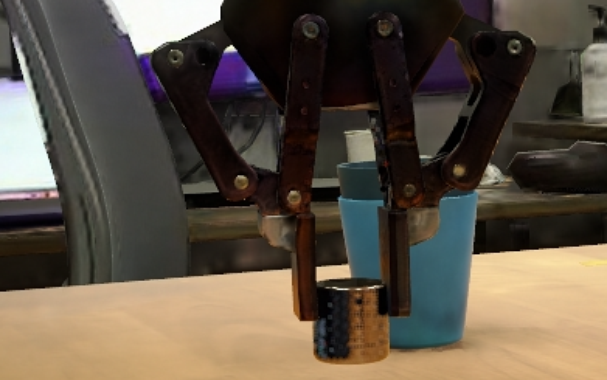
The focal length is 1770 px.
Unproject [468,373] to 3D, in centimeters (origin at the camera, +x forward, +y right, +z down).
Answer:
(88.9, 8.3, 9.2)

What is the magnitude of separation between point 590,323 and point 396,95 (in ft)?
1.501

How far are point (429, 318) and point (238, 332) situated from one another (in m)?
0.145

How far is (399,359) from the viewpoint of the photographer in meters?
0.939

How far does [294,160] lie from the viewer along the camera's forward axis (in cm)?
61.2

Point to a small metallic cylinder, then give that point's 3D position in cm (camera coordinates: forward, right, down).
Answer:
[353, 328], at (61.9, 1.7, 4.8)

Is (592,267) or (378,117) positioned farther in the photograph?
(592,267)

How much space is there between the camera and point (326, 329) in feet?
2.043

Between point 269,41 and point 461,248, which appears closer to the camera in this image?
point 269,41

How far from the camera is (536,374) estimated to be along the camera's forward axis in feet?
2.876

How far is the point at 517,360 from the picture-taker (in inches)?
36.16

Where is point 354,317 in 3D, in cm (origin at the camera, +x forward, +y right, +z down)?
(61.9, 1.8, 4.5)

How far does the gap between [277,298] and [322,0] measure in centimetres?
60.4

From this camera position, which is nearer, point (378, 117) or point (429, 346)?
point (378, 117)

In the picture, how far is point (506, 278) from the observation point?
1255 mm

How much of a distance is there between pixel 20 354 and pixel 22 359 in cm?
1.7

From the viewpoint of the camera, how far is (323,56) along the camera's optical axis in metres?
0.607

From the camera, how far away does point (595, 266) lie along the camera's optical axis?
4.282ft
